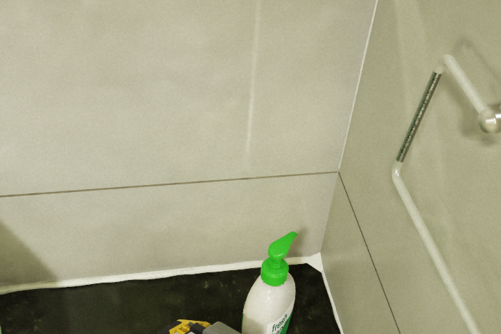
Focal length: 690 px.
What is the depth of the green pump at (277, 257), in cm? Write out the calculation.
True span ≈ 5.4 cm
Edges: (271, 285), (282, 236)
Apparent span = √((282 - 271)² + (285 - 236)²) = 50 px
Depth = focal length × true span / apparent span = 690 × 5.4 / 50 = 74.5 cm
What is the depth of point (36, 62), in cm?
63.0
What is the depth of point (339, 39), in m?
0.677
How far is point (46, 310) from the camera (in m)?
0.833
